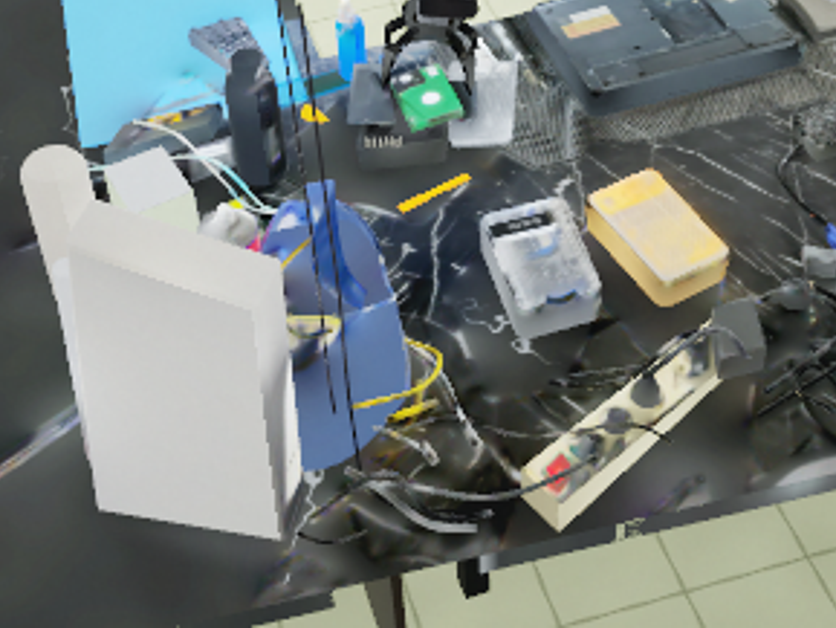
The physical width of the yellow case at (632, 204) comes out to 0.10 m.
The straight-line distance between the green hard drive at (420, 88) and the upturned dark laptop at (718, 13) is 0.43 m.
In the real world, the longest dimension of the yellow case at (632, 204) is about 0.17 m.
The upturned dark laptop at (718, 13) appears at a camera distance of 2.08 m.
